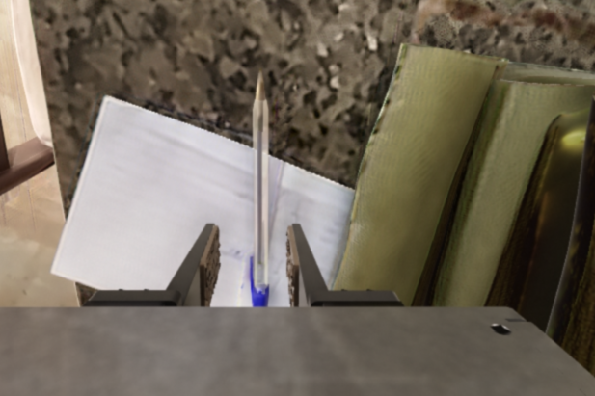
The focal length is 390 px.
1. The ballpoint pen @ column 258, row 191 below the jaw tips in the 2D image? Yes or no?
No.
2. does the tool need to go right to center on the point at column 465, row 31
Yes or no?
yes
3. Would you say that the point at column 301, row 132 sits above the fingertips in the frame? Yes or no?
Yes.
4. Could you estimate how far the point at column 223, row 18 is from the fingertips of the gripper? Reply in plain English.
Distance from the fingertips to the point at column 223, row 18: 11.6 cm.
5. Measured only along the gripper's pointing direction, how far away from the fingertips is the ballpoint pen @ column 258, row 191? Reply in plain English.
The gripper's remaining advance to be level with the ballpoint pen @ column 258, row 191 is 1.9 cm.
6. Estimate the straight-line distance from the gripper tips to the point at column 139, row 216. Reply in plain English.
From the end effector fingertips to the point at column 139, row 216 it is 7.5 cm.
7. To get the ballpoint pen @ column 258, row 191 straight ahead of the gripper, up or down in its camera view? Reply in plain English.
To point straight at the ballpoint pen @ column 258, row 191, the robot's hand shifts in its camera picture up.
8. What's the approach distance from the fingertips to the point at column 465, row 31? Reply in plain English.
In the pointing direction, the distance still to close between the jaws and the point at column 465, row 31 is 1.3 cm.
